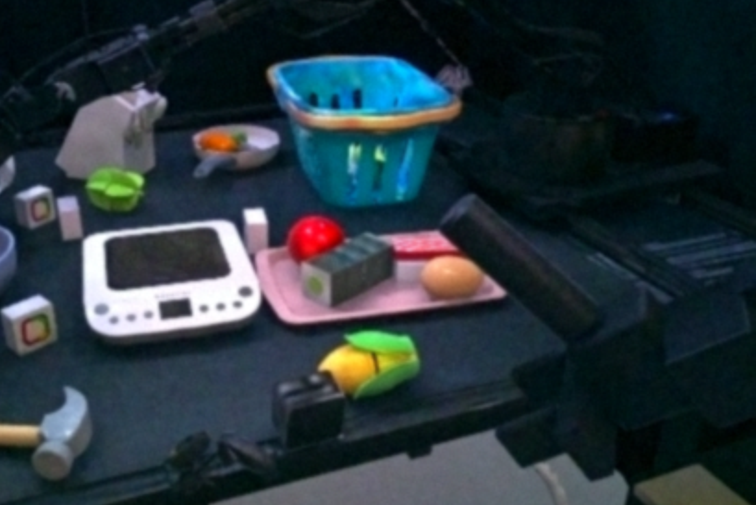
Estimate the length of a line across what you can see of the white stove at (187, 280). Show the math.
True size ≈ 15.4 cm
Edges: (83, 292), (255, 273)
Size in the image = √((255 - 83)² + (292 - 273)²) = 173 px
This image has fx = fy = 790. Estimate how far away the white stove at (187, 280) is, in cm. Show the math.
Distance from the camera = focal length × true size / size in the image = 790 × 15.4 / 173 = 70.3 cm
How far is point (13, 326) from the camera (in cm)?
65.8
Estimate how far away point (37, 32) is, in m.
1.107
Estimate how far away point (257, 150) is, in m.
1.036
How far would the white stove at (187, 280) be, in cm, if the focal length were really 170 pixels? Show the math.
Distance from the camera = focal length × true size / size in the image = 170 × 15.4 / 173 = 15.1 cm
